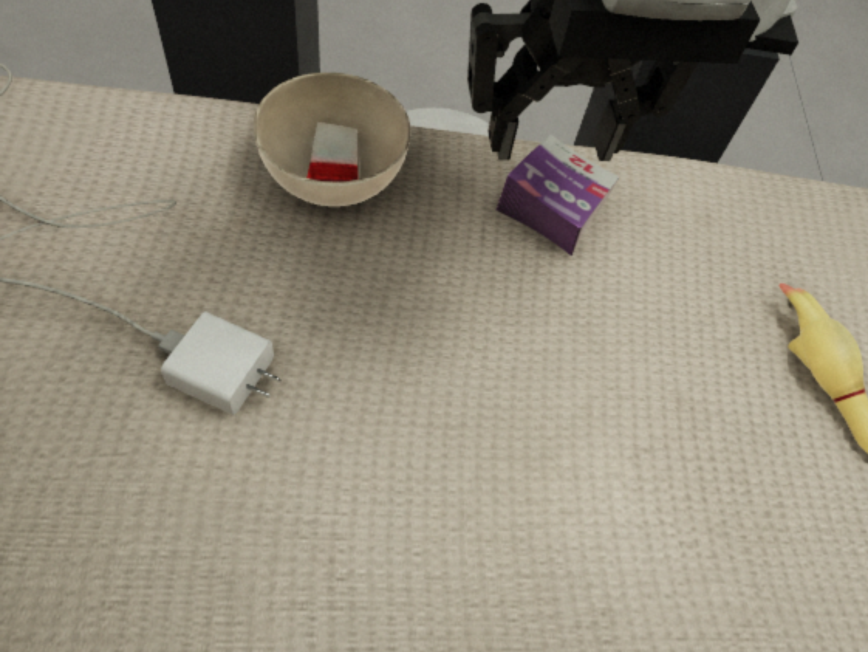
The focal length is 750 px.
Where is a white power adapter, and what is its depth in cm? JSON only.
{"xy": [201, 358], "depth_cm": 47.5}
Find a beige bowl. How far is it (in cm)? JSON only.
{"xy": [313, 93], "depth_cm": 59.6}
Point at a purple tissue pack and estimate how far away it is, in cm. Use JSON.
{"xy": [537, 200], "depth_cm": 57.6}
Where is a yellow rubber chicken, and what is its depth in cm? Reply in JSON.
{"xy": [830, 372], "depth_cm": 55.3}
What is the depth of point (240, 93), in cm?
84.5
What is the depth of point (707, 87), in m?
0.83
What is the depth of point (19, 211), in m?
0.53
